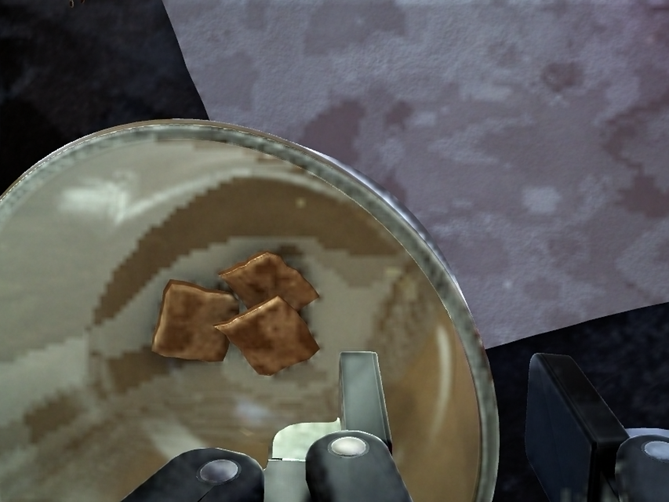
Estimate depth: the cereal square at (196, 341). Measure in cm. Around 22.2 centimetres
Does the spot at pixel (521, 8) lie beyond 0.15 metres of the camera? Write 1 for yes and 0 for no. 1
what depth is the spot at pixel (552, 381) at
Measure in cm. Around 15.4 centimetres
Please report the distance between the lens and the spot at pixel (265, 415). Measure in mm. Around 227 millimetres
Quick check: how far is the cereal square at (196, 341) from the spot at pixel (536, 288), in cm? Around 8.6 centimetres
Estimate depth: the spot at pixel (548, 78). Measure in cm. Around 19.2 centimetres
